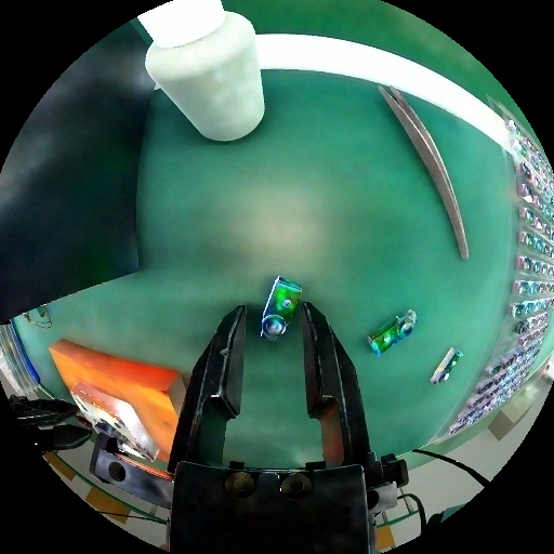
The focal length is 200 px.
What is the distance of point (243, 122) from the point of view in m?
0.07

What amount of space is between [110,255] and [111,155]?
0.05 m

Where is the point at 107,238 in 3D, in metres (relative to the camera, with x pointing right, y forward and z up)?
(-0.077, 0.069, 0.017)

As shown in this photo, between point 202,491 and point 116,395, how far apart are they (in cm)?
14.0

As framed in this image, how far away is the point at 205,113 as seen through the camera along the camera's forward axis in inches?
2.10

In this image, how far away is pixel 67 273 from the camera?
4.7 cm

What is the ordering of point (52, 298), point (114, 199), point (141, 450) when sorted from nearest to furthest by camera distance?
point (52, 298)
point (114, 199)
point (141, 450)

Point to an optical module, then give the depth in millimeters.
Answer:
(287, 293), 95 millimeters

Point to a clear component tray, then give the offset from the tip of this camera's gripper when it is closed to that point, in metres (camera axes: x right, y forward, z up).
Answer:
[475,392], offset (0.214, 0.016, -0.109)

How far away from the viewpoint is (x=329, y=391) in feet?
0.17

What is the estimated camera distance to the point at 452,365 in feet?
0.35

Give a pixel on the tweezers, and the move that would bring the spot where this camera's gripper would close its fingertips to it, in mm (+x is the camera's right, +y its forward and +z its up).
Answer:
[409,121], offset (72, -32, 96)

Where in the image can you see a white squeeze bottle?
(190, 69)

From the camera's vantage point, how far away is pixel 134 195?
0.279 feet

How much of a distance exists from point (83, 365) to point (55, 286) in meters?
0.11

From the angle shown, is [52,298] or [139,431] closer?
[52,298]

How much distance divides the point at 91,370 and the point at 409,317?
21.9 centimetres

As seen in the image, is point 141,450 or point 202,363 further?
point 141,450

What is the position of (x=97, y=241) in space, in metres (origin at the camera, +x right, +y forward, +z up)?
(-0.077, 0.063, 0.015)

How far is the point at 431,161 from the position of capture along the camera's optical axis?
7.7 cm

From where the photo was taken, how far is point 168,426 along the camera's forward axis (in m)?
0.10
